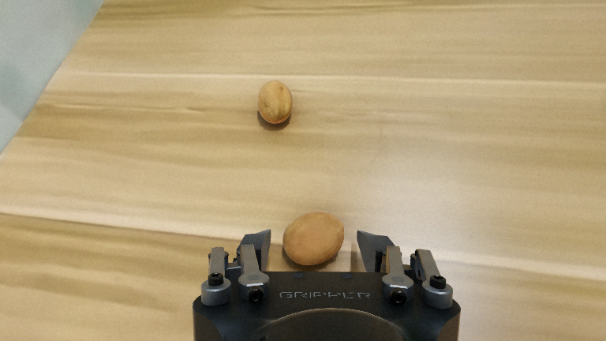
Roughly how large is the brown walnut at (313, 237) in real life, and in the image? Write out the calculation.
Physical span ≈ 4.1 cm
Edges: (283, 237), (343, 237)
Span in pixels = 343 - 283 = 60 px
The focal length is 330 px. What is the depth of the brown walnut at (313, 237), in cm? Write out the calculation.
Distance = focal length * physical span / span in pixels = 330 * 4.1 / 60 = 22.5 cm
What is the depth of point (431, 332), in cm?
10.3
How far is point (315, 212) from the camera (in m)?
0.228
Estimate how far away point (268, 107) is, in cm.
28.0
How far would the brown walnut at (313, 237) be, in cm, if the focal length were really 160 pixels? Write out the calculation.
Distance = focal length * physical span / span in pixels = 160 * 4.1 / 60 = 10.9 cm
